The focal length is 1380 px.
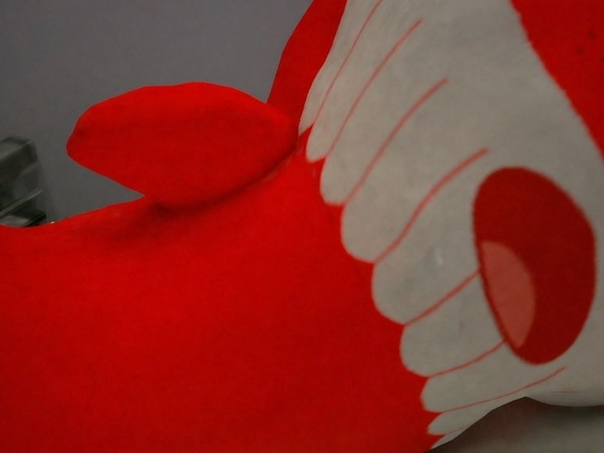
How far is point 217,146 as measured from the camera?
261mm

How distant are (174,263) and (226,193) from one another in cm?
1.7

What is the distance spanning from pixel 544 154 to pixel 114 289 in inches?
3.35

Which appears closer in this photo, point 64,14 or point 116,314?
point 116,314

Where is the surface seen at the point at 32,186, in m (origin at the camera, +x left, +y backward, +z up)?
(0.095, -0.488, 0.014)

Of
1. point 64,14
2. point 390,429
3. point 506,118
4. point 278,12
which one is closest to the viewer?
point 506,118

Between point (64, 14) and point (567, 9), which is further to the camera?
point (64, 14)

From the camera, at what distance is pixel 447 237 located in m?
0.257

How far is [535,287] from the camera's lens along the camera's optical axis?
0.265m

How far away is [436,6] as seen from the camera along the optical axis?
0.833 ft

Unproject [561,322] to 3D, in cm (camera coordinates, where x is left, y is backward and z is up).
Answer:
(-5.1, -27.4, -1.9)

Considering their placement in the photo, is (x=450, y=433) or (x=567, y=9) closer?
(x=567, y=9)

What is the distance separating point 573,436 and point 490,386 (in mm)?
41

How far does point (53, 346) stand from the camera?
10.16 inches

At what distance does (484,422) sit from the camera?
314 mm

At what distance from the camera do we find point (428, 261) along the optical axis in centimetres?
25.7

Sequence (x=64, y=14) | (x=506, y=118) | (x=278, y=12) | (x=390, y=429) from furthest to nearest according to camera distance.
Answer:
1. (x=64, y=14)
2. (x=278, y=12)
3. (x=390, y=429)
4. (x=506, y=118)

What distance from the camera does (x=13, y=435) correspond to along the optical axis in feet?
0.852

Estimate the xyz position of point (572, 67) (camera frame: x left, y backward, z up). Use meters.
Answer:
(-0.050, -0.256, 0.030)

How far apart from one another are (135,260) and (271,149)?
0.034 meters

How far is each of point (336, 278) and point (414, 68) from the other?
0.137ft

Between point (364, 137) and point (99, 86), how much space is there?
21.0 centimetres

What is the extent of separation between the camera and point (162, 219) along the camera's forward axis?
0.896ft
